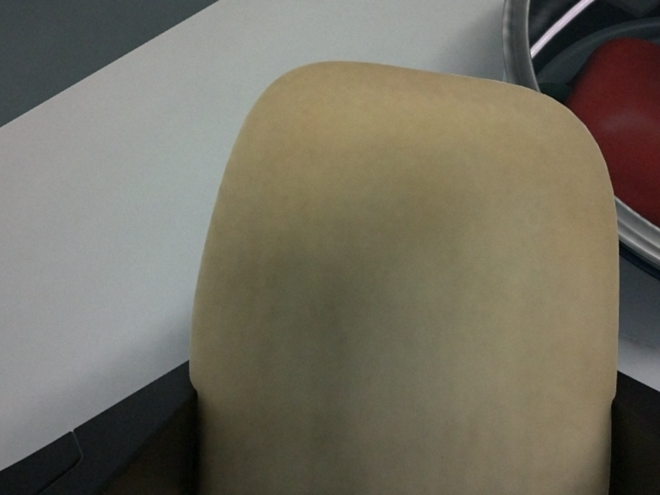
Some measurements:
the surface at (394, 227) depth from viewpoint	3.1 inches
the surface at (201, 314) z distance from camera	3.4 inches
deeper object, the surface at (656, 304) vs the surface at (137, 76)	the surface at (137, 76)
